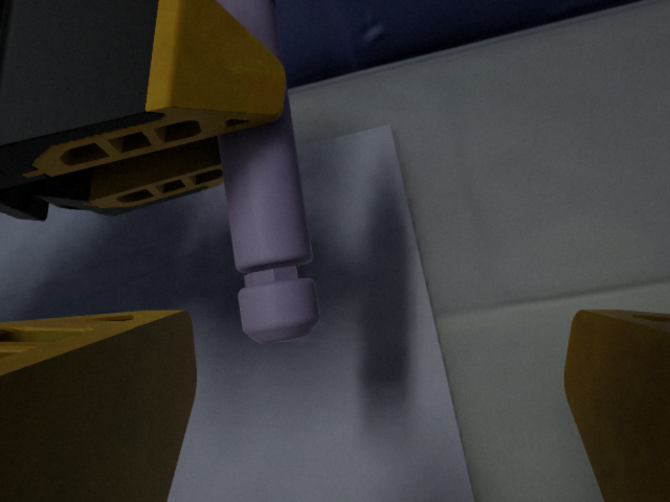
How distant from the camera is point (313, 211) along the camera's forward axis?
306 millimetres

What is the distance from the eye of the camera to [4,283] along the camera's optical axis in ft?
1.098

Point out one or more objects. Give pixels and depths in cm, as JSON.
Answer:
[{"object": "light purple tapered cylinder", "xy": [249, 177], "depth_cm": 15.7}]

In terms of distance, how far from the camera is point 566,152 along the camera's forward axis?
28.9 cm

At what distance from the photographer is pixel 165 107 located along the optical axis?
13.0 cm

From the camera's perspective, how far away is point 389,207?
0.293 m

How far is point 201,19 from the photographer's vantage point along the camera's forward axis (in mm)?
137

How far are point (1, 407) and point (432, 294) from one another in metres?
0.228

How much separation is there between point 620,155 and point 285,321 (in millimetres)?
206

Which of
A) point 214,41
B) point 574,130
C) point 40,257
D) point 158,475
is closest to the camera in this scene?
point 158,475

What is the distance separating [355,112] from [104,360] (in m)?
0.305

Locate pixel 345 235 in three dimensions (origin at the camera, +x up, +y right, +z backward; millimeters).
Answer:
(8, 5, -290)

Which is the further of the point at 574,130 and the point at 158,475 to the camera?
the point at 574,130

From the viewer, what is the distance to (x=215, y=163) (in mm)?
179

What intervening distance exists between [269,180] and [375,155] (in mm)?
169

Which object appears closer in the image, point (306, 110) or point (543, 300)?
point (543, 300)

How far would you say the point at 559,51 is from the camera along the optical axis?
1.095ft

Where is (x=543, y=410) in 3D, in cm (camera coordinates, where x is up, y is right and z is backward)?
(-6.0, 7.8, -21.9)
